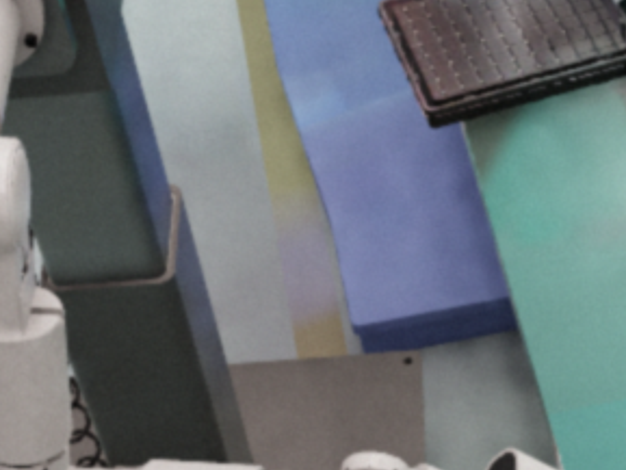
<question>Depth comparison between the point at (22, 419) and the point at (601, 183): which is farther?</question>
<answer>The point at (601, 183).</answer>
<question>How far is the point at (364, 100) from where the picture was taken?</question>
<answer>Approximately 3.12 m.</answer>
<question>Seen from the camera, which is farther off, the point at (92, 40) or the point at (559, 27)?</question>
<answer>The point at (559, 27).</answer>
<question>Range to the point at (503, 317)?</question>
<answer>Approximately 2.84 m.</answer>
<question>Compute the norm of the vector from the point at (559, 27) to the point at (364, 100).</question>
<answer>Approximately 0.91 m.</answer>
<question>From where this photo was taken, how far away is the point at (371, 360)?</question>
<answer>Approximately 2.49 m.</answer>
